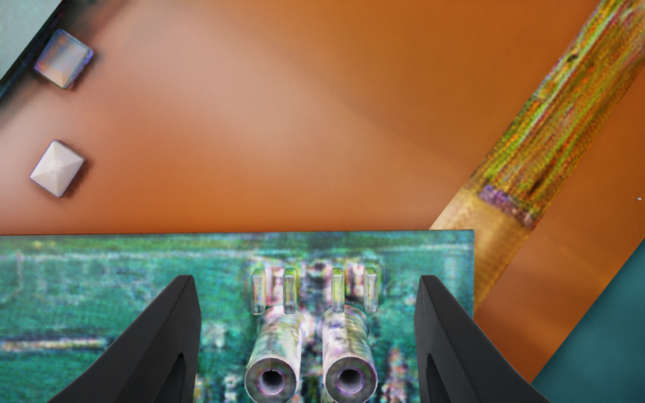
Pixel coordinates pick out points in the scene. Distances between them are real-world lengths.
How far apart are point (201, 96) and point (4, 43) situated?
0.044m

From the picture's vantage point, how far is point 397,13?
13.4 cm

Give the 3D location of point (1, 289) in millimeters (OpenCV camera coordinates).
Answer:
(-78, 21, 136)

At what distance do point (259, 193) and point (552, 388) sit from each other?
0.096 m

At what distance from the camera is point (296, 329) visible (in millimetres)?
128

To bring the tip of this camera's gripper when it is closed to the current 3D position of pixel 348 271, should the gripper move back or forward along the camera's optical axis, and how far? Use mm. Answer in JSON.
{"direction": "forward", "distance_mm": 21}

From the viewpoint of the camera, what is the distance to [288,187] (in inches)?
5.44

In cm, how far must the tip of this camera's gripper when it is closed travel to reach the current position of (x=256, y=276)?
1.8

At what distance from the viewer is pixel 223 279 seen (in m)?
0.136

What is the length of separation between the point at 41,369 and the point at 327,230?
7.8 cm

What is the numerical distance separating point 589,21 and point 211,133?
0.313ft

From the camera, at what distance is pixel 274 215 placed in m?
0.139

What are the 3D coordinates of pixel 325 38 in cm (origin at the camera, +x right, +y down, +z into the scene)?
(0.1, -3.9, 13.5)

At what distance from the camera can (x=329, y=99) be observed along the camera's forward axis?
13.6 centimetres

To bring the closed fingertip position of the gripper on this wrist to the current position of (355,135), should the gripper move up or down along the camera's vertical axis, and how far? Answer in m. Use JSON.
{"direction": "up", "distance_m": 0.036}

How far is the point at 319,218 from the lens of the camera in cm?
13.9

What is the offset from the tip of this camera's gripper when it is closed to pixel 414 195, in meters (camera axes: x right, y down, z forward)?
(0.026, -0.021, 0.024)

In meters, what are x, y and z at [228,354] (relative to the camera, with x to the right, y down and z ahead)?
(-0.023, 0.038, 0.138)

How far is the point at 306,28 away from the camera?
0.134 m

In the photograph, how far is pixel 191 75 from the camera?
0.135 meters

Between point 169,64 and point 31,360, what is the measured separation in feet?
0.264

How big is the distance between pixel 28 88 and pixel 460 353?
0.384 ft
